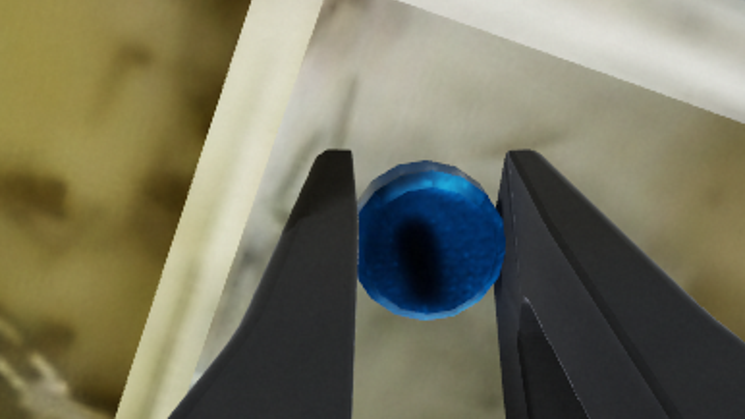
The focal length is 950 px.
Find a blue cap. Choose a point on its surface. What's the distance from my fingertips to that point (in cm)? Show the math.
Where the fingertips would meet: pixel (423, 194), depth: about 9.7 cm
Blue cap: pixel (456, 238), depth: about 9.2 cm
Forward = object depth - fingertip depth = 9.2 - 9.7 = -0.5 cm
Right of the fingertips: about 0.3 cm
Down from the fingertips: about 0.4 cm
Straight-line distance = sqrt(forward^2 + right^2 + down^2) = sqrt((-0.5)^2 + 0.3^2 + 0.4^2) = 0.7 cm
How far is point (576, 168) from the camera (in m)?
0.10
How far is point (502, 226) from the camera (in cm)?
9.3
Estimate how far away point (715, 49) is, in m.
0.06
